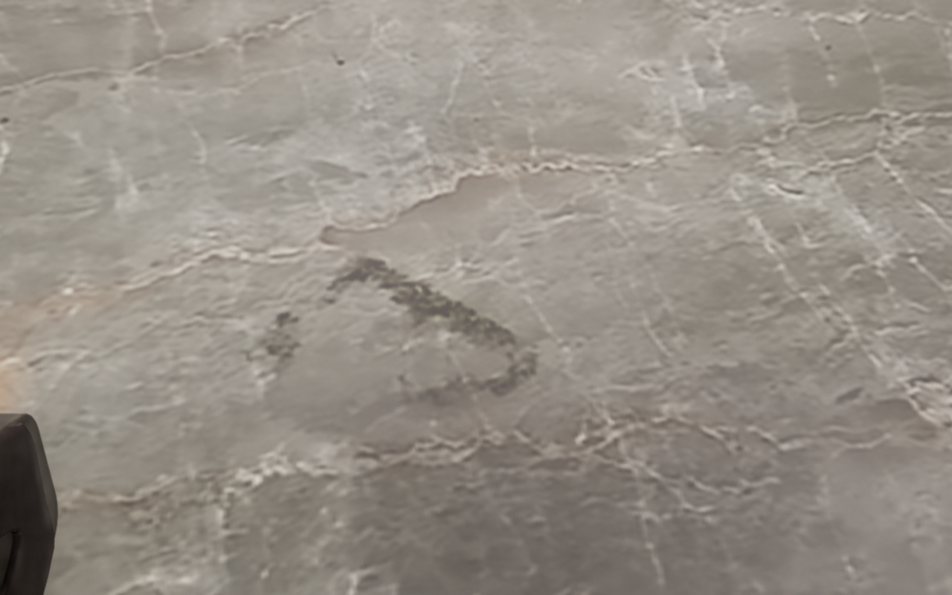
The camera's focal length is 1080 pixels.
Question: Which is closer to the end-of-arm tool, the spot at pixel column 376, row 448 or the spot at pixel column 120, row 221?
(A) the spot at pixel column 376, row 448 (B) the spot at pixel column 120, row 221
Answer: (A)

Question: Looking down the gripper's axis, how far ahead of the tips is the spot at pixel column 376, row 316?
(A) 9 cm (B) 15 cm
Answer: (A)

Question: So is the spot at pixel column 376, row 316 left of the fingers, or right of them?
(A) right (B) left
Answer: (B)

